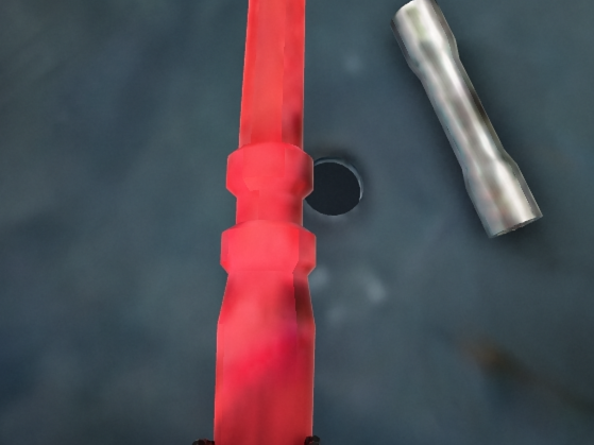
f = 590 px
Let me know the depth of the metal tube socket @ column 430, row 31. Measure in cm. Approx. 16.7 cm.
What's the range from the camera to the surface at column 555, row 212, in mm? Approx. 174 mm.
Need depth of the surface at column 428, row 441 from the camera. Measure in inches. Approx. 6.2 in.
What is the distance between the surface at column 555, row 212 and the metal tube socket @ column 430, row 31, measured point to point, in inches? Approx. 2.5 in.
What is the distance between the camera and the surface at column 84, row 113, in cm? Approx. 17.9 cm.
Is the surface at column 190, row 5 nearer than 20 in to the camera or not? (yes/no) Yes.
